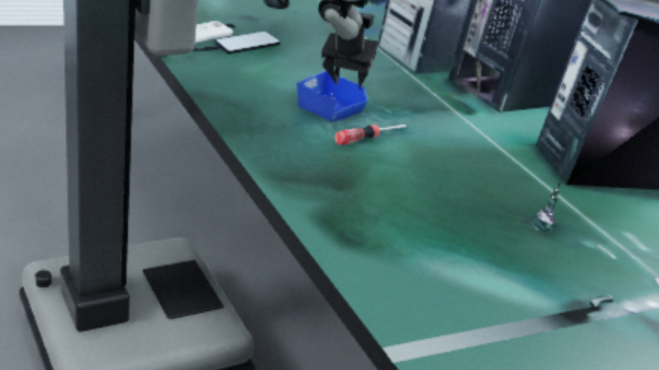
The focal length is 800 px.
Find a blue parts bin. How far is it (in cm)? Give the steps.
Pixel: (315, 100)
Endpoints: (297, 82), (362, 110)
Size in pixels = √((362 − 297)² + (110 − 82)²) = 71 px
Real size ≈ 15.6 cm
Depth = focal length × real size ÷ size in pixels = 800 × 15.6 ÷ 71 = 175.8 cm
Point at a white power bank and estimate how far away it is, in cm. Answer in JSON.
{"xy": [224, 30], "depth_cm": 198.1}
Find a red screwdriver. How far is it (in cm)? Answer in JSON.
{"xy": [343, 139], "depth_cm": 161.3}
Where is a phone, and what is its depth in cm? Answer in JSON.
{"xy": [256, 39], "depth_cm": 198.1}
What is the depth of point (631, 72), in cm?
149.9
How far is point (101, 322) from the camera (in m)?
1.89
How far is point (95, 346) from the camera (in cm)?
185.2
